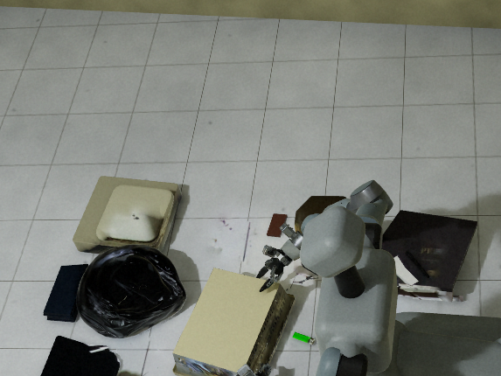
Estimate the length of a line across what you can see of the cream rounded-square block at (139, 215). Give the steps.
Actual span ≈ 25.8 cm
Endpoints: (104, 211), (166, 219)
Span in the image = √((166 − 104)² + (219 − 211)²) = 63 px
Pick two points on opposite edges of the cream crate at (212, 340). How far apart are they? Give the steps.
Actual span ≈ 32.3 cm
Endpoints: (191, 314), (275, 349)
Span in the image = √((275 − 191)² + (349 − 314)²) = 91 px
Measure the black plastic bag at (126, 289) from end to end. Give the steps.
Actual span ≈ 39.3 cm
Endpoints: (79, 314), (173, 265)
Span in the image = √((173 − 79)² + (314 − 265)²) = 106 px
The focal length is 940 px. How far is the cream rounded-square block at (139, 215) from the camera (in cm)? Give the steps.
Depth = focal length × actual span ÷ span in the image = 940 × 25.8 ÷ 63 = 385.0 cm
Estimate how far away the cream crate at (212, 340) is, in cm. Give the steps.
Depth = focal length × actual span ÷ span in the image = 940 × 32.3 ÷ 91 = 333.6 cm
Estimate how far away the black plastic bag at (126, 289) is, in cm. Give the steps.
Depth = focal length × actual span ÷ span in the image = 940 × 39.3 ÷ 106 = 348.5 cm
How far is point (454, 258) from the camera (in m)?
3.416
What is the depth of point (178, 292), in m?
3.448
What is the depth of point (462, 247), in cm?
344.0
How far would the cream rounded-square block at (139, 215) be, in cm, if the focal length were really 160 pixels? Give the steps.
Depth = focal length × actual span ÷ span in the image = 160 × 25.8 ÷ 63 = 65.5 cm
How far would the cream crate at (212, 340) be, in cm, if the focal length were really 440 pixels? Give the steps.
Depth = focal length × actual span ÷ span in the image = 440 × 32.3 ÷ 91 = 156.2 cm
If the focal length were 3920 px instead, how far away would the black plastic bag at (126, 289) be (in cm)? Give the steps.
Depth = focal length × actual span ÷ span in the image = 3920 × 39.3 ÷ 106 = 1453.4 cm
